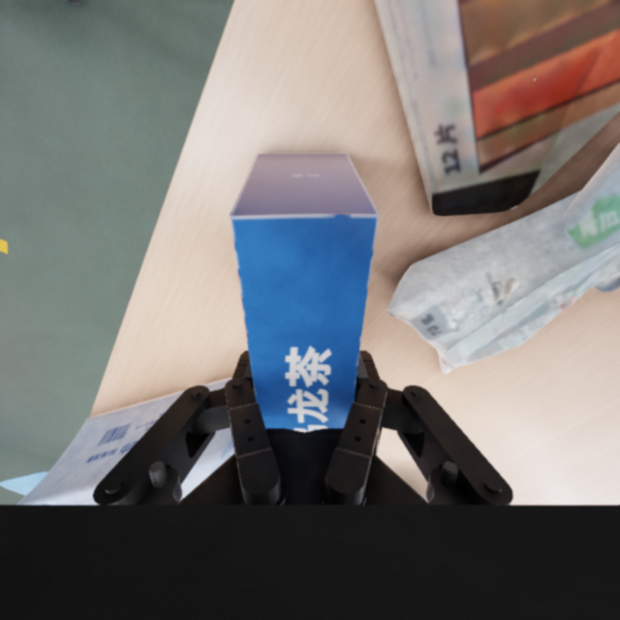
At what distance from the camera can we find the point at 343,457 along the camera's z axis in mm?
107

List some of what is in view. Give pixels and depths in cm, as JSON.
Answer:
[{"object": "crumpled plastic packet", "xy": [468, 322], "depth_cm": 20.6}]

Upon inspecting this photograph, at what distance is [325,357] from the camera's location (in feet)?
0.471

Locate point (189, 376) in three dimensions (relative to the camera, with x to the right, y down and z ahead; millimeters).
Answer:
(-107, 59, 290)

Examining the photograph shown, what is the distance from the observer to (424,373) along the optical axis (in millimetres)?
289

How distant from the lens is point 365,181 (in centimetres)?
19.0

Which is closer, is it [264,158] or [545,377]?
[264,158]

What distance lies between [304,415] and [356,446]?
5.8 cm

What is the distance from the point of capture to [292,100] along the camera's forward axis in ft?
0.543

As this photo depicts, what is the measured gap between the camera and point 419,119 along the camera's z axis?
0.165 metres

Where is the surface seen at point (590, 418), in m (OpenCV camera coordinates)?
(0.283, 0.109, 0.329)

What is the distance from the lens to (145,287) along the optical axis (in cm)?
23.3

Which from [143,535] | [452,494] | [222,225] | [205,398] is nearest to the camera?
[143,535]

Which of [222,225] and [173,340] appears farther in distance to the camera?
[173,340]

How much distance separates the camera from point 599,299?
0.241 metres

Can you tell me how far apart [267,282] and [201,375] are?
0.650 feet

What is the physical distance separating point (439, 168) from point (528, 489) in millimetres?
448

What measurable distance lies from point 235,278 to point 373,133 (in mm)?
125
